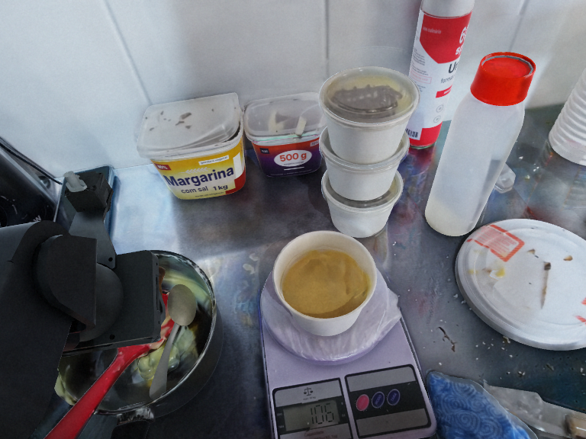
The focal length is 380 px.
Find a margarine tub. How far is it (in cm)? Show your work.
Position in the image: (209, 165)
Opposite edges: (170, 188), (243, 146)
Size in the image = sqrt((243 - 170)**2 + (188 - 146)**2) = 84 px
Real size ~ 13.0 cm
Distance = focal length * real size / size in the image = 380 * 13.0 / 84 = 58.8 cm
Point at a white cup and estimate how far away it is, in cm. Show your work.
Position in the image: (313, 282)
Opposite edges: (295, 237), (356, 318)
Size in the image = sqrt((356 - 295)**2 + (318 - 237)**2) = 101 px
Real size ~ 10.2 cm
Distance = focal length * real size / size in the image = 380 * 10.2 / 101 = 38.4 cm
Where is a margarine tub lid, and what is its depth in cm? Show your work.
Position in the image: (169, 120)
Opposite edges: (138, 134), (241, 118)
Size in the image = sqrt((241 - 138)**2 + (134 - 118)**2) = 104 px
Real size ~ 14.6 cm
Distance = focal length * real size / size in the image = 380 * 14.6 / 104 = 53.3 cm
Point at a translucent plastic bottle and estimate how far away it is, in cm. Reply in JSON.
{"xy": [465, 165], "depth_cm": 41.1}
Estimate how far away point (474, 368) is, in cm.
40.0
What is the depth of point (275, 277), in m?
0.378
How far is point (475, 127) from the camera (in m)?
0.378
